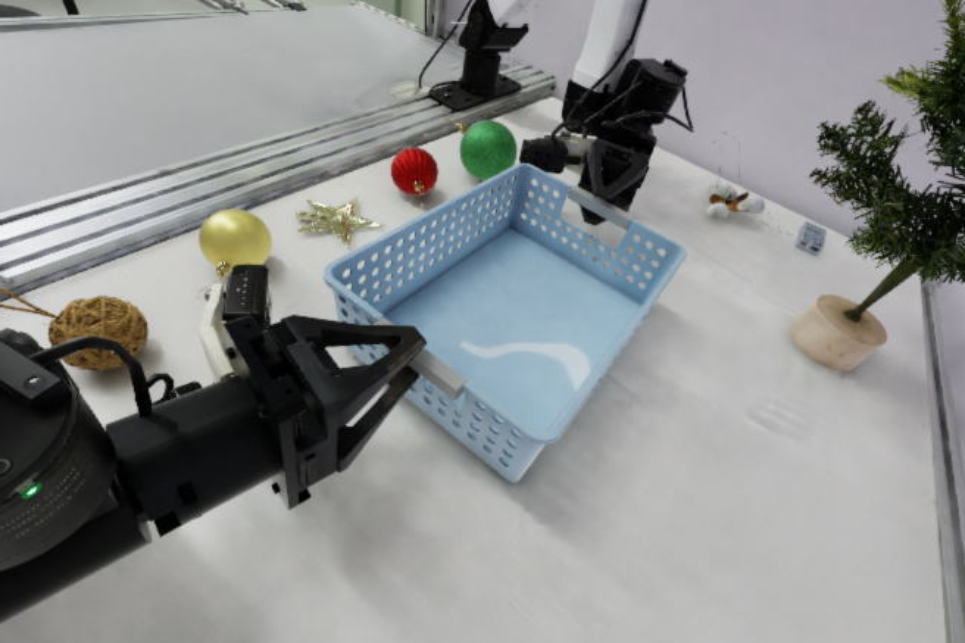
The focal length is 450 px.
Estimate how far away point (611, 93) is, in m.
0.569
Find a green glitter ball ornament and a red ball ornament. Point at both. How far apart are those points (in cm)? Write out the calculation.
Green glitter ball ornament: at (481, 147), depth ≈ 57.8 cm
Red ball ornament: at (409, 172), depth ≈ 53.2 cm
Offset across the image ≈ 9.6 cm
Depth offset = 57.8 − 53.2 = 4.6 cm
Distance = √(offset across the image² + depth offset²) = √(9.6² + 4.6²) = 10.6 cm
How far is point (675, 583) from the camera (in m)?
0.310
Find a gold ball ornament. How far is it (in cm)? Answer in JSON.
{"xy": [231, 237], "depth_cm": 38.6}
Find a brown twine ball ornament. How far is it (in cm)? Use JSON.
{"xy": [100, 321], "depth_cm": 31.0}
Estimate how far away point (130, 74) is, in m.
0.643
